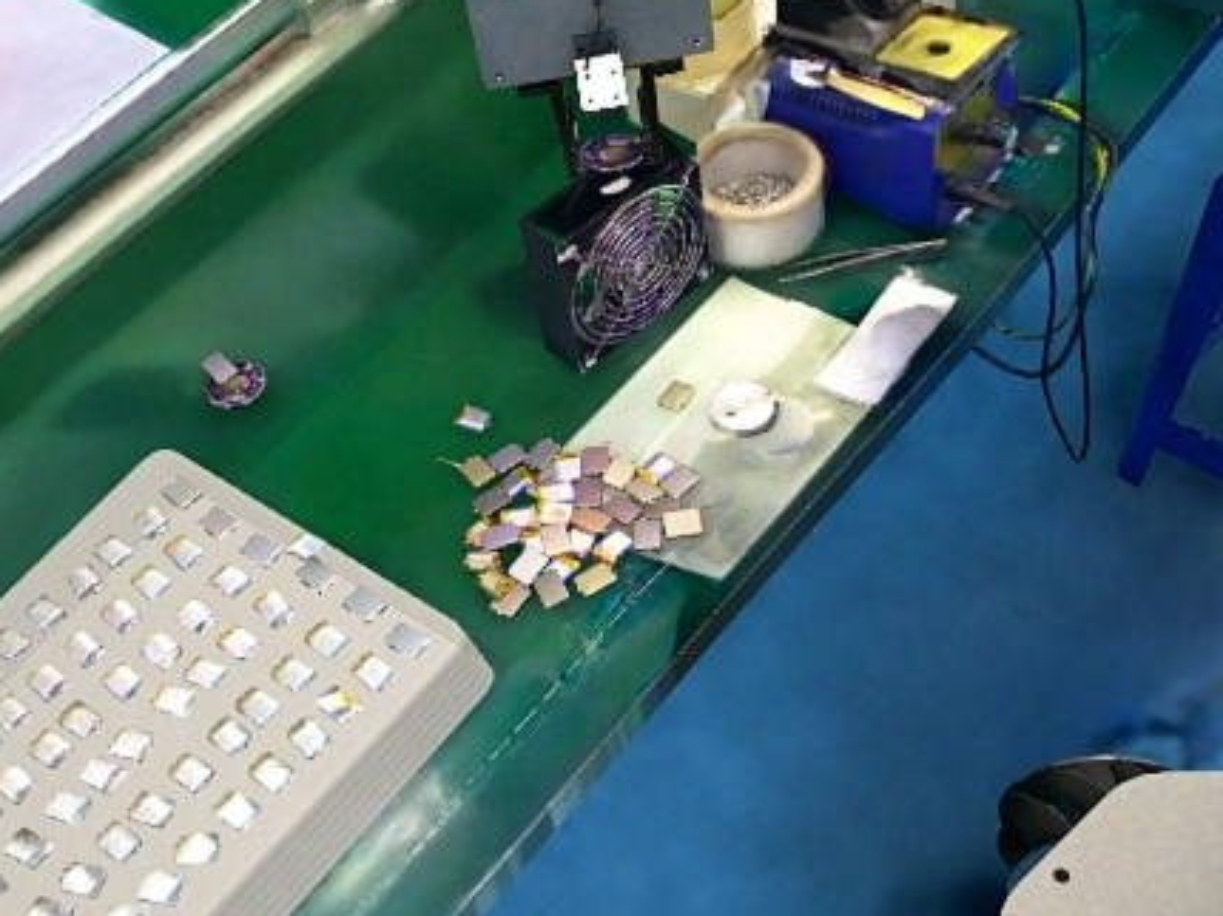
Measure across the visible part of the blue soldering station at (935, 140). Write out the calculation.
True size ~ 14.8 cm
Edges: (805, 135), (1014, 143)
Size in the image = sqrt((1014 - 805)**2 + (143 - 135)**2) = 209 px
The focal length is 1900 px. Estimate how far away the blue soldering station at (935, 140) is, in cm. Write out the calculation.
Distance from the camera = focal length * true size / size in the image = 1900 * 14.8 / 209 = 134.5 cm
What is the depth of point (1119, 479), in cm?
210.4
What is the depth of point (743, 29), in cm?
142.5
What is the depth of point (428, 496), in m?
1.276
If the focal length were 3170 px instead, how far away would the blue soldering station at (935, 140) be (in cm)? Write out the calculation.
Distance from the camera = focal length * true size / size in the image = 3170 * 14.8 / 209 = 224.5 cm
